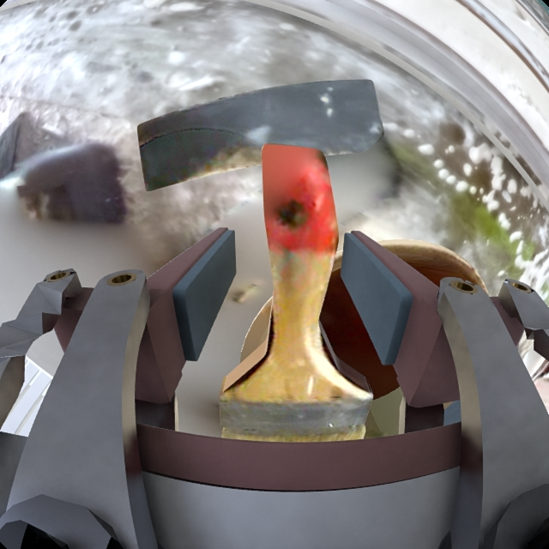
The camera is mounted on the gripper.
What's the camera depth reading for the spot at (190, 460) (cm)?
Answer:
1.8 centimetres
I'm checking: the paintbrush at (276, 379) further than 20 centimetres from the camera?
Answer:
nope
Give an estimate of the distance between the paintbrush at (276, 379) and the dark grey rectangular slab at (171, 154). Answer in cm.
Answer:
14.5 centimetres
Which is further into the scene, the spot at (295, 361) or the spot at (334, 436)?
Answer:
the spot at (334, 436)
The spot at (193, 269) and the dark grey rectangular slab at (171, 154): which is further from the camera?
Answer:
the dark grey rectangular slab at (171, 154)
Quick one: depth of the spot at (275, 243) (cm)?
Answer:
10.6 centimetres
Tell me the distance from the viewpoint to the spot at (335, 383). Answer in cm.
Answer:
13.4 centimetres
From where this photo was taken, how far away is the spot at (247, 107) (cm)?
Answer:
13.2 centimetres
